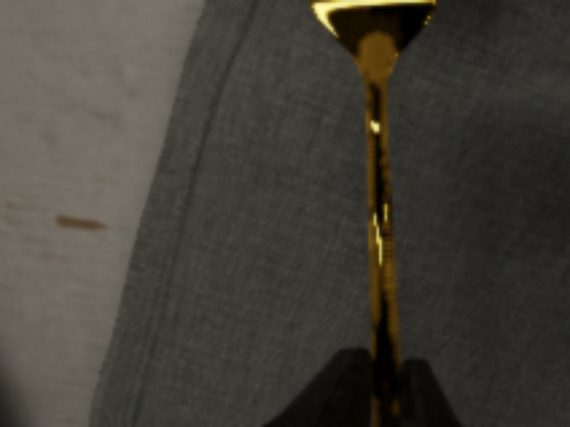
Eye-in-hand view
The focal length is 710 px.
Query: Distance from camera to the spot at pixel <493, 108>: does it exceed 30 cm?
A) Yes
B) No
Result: B
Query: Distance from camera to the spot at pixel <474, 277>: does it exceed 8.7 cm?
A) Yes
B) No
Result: A
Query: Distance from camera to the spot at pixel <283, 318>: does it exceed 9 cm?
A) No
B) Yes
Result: B
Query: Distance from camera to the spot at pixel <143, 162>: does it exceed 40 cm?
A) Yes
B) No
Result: B
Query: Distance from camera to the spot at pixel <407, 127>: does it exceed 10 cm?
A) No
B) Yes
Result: B
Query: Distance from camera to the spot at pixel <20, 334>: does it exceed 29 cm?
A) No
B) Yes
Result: A
